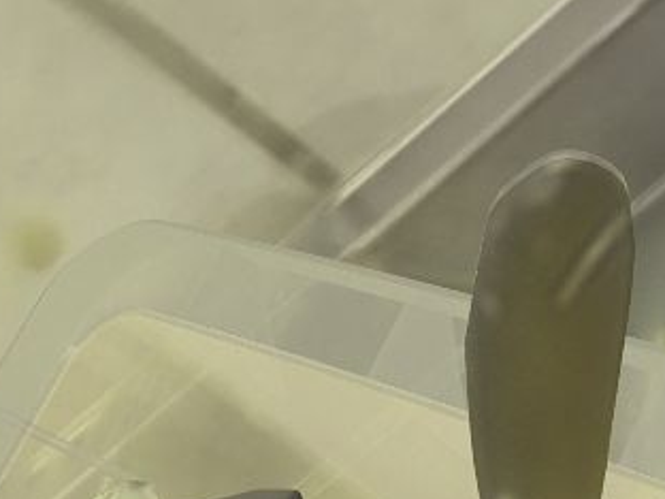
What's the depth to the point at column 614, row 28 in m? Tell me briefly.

It's roughly 0.355 metres from the lens.

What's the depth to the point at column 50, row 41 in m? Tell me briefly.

It's roughly 0.326 metres from the lens.

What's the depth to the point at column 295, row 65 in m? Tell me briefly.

It's roughly 0.354 metres from the lens.

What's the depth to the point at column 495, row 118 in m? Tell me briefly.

It's roughly 0.365 metres from the lens.

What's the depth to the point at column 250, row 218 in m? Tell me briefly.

It's roughly 0.385 metres from the lens.

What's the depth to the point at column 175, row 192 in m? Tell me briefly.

It's roughly 0.370 metres from the lens.

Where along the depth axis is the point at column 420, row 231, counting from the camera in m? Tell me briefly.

Its depth is about 0.380 metres.

